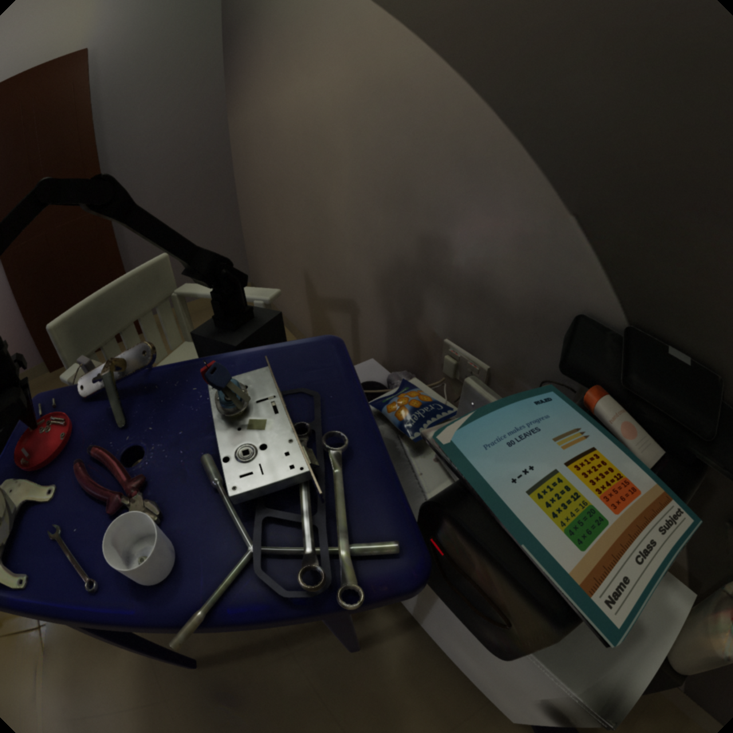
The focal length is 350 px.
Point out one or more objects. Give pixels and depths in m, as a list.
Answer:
- blue green notebook [568, 512]: 0.290 m
- white plastic cup [141, 532]: 0.292 m
- silver combination spanner [67, 552]: 0.257 m
- blue snack bag [427, 412]: 0.706 m
- metal door handle [109, 374]: 0.426 m

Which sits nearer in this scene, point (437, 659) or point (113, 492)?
point (113, 492)

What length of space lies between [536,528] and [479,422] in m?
0.149

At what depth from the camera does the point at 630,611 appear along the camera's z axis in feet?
0.629

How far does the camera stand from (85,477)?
0.335 meters

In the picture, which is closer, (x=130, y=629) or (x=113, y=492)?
(x=130, y=629)

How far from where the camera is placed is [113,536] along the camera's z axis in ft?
0.855

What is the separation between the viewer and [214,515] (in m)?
0.329

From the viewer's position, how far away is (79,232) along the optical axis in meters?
1.547

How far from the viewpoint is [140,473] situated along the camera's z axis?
36.8 centimetres

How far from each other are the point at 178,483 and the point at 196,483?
0.024 m

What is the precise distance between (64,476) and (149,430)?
15.7 cm

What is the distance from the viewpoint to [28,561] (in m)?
0.236

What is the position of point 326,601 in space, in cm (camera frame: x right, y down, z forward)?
(-3.6, 21.0, 26.3)

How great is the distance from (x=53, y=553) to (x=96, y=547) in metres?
0.073

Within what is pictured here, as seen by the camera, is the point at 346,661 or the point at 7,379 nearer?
the point at 7,379

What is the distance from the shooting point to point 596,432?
37.2 cm

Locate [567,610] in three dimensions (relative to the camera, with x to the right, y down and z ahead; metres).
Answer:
(0.184, 0.223, 0.228)
